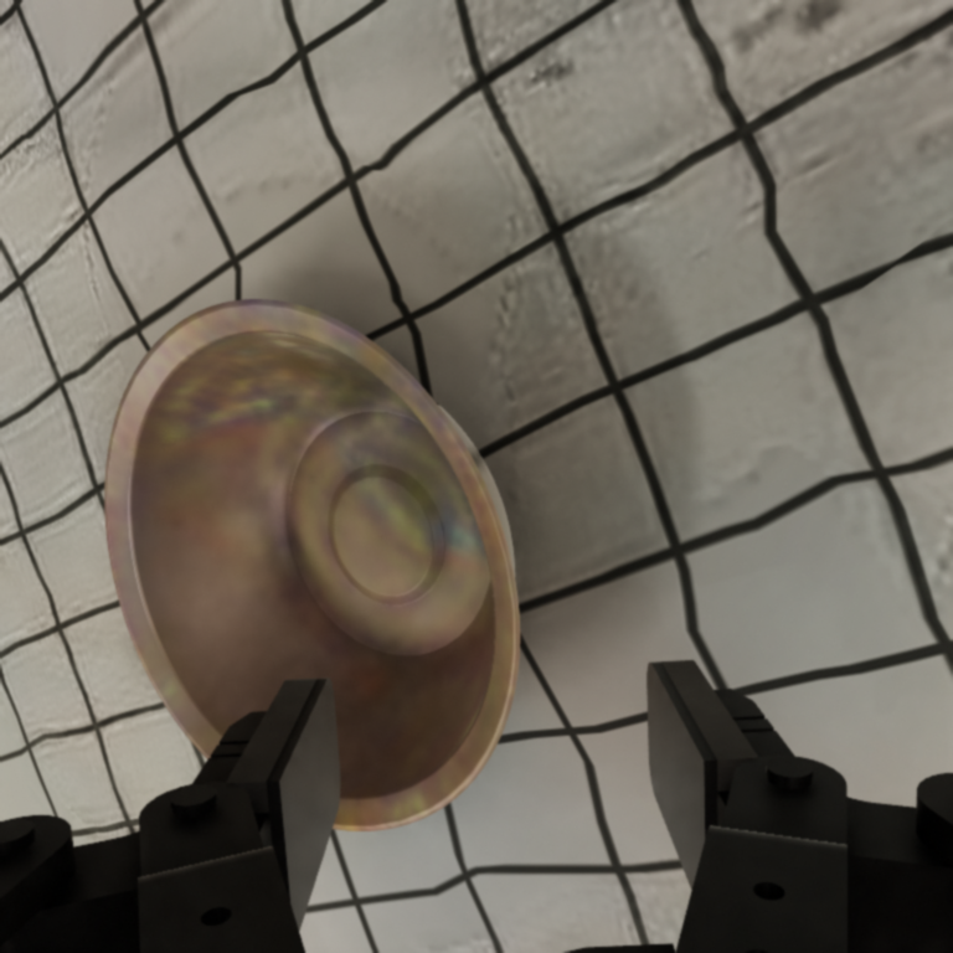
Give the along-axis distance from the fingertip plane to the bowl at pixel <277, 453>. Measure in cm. 13.5
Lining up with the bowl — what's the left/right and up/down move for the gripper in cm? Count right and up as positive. [-6.1, 2.6]
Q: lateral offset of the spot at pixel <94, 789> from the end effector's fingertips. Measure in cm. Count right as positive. -14.7
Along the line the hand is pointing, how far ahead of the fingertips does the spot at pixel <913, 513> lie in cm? 5.3
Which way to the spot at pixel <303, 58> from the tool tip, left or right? left
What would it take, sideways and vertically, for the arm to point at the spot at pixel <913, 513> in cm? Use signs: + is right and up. [8.7, 2.5]
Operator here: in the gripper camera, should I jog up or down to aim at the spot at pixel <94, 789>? down
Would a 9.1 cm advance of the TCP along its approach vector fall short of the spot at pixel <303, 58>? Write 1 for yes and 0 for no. 1
